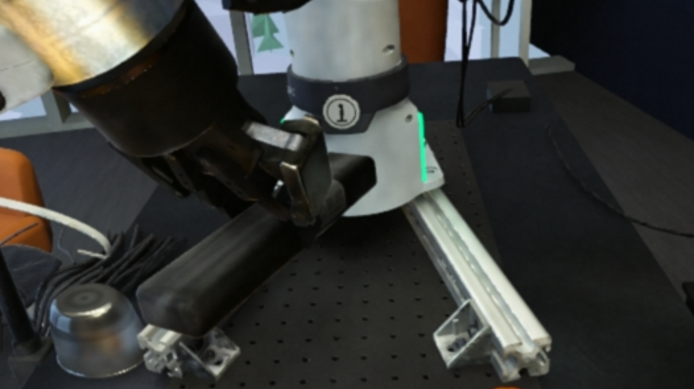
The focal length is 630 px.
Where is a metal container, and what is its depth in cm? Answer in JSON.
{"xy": [99, 310], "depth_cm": 55.4}
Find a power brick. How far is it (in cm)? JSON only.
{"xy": [177, 288], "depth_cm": 33.1}
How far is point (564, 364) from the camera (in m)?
0.532
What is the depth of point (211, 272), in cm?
34.2
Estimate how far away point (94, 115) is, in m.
0.279
